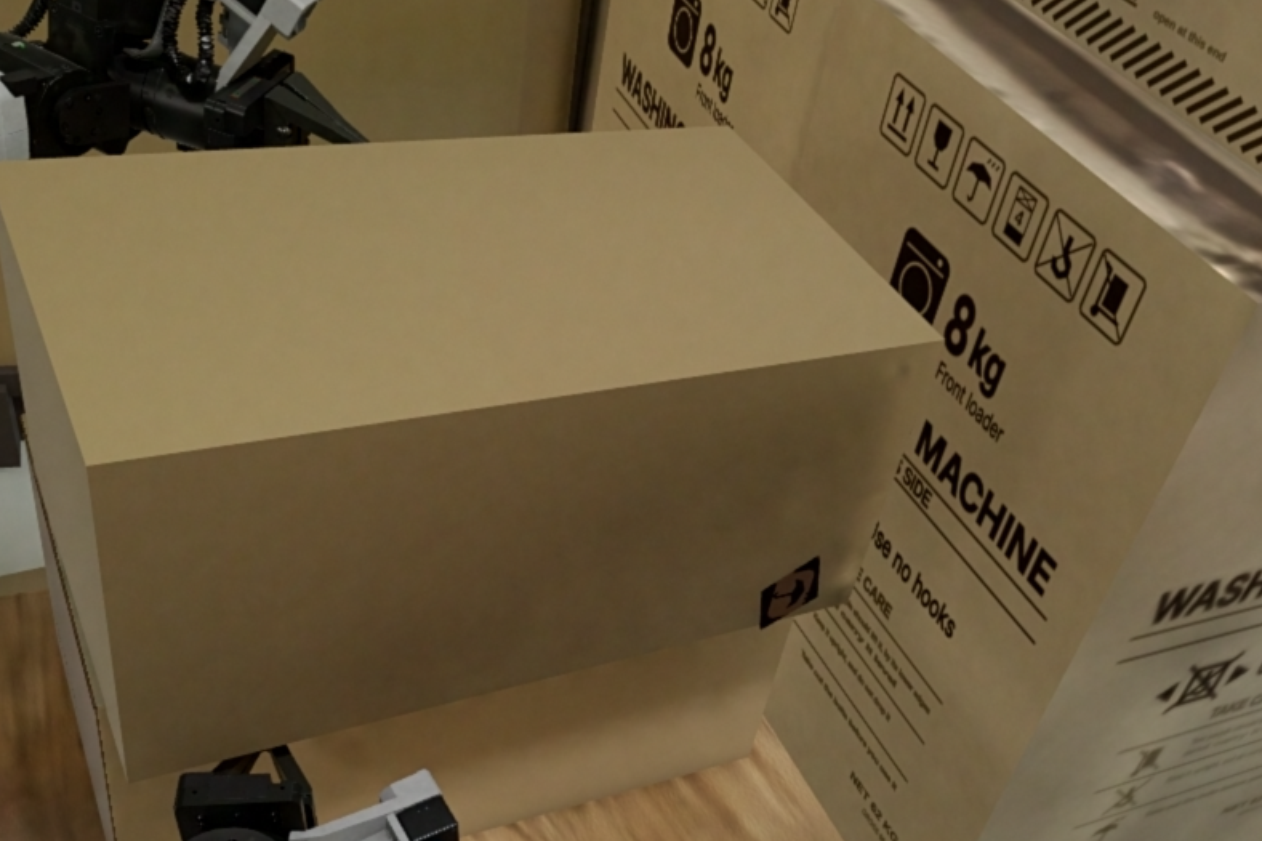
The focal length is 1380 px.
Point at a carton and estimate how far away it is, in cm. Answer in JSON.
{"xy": [343, 474], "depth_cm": 68.1}
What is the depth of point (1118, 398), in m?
1.178
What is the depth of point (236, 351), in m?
0.688
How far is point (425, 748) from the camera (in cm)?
94.2
